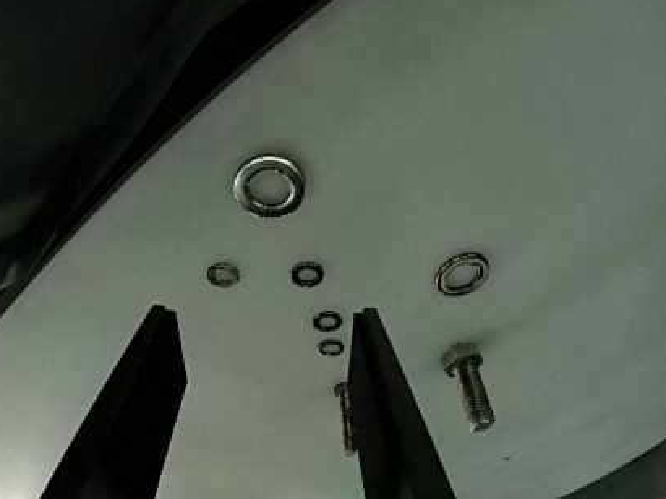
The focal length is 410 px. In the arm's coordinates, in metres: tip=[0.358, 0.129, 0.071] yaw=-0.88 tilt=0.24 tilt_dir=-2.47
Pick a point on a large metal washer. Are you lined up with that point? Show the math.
Large metal washer: pixel (298, 195)
Going straight down, the gripper lands at: (274, 177)
Gap right in the picture ≈ 0.012 m
Gap up in the picture ≈ -0.009 m
Picture right, in the arm's axes = (cos(yaw), sin(yaw)) = (cos(-0.88), sin(-0.88)) = (0.637, -0.771)
Picture up, in the arm's axes = (-sin(yaw), cos(yaw)) = (0.771, 0.637)
Move = gap right × picture right + gap up × picture up = 0.012 × (0.637, -0.771) + (-0.009) × (0.771, 0.637) = (0.001, -0.015) m
Target = tip + move = (0.358, 0.129) + (0.001, -0.015) = (0.359, 0.114) m
Length of the move = √(0.001² + (-0.015)²) = 0.015 m
Lined up (within 0.02 m)? 0.015 < 0.02, so yes
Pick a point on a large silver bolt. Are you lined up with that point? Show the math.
Large silver bolt: pixel (475, 402)
Going straight down, the gripper lands at: (274, 177)
Gap right in the picture ≈ 0.135 m
Gap up in the picture ≈ -0.146 m
Picture right, in the arm's axes = (cos(yaw), sin(yaw)) = (cos(-0.88), sin(-0.88)) = (0.637, -0.771)
Picture up, in the arm's axes = (-sin(yaw), cos(yaw)) = (0.771, 0.637)
Move = gap right × picture right + gap up × picture up = 0.135 × (0.637, -0.771) + (-0.146) × (0.771, 0.637) = (-0.027, -0.197) m
Target = tip + move = (0.358, 0.129) + (-0.027, -0.197) = (0.331, -0.068) m
Length of the move = √((-0.027)² + (-0.197)²) = 0.199 m
Lined up (within 0.02 m)? 0.199 ≥ 0.02, so no
